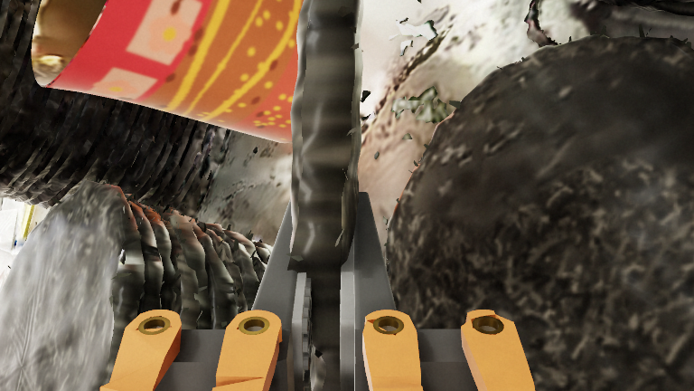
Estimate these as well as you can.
Q1. Along the viewing direction, how far away is the spot at pixel x=480, y=281 in cm? No need to be exact. Write numbers in words.
A1. Thirty-six centimetres.

Q2. What's the depth of the spot at pixel x=120, y=175 in this frame in cm? No need to be exact. Write numbers in words.
A2. Sixty centimetres.

Q3. Going by depth from the camera, is the spot at pixel x=122, y=321 the nearer one relative to the spot at pixel x=504, y=213? True or false?
A3. True.

Q4. Compute the norm of the vector from the spot at pixel x=480, y=281 to the spot at pixel x=110, y=279. In cm, please. No need to be exact. Write numbers in words.
A4. Eighteen centimetres.

Q5. Next, the distance between the spot at pixel x=318, y=134 and the spot at pixel x=122, y=321. In cm, please. No need to be exact. Write numbers in words.
A5. Nineteen centimetres.

Q6. camera to the spot at pixel x=318, y=134 longer than camera to the spot at pixel x=110, y=279? True or false?
A6. False.

Q7. Estimate the camera's range to the spot at pixel x=536, y=168. In cm, please. No need to be exact. Write numbers in words.
A7. Thirty-six centimetres.

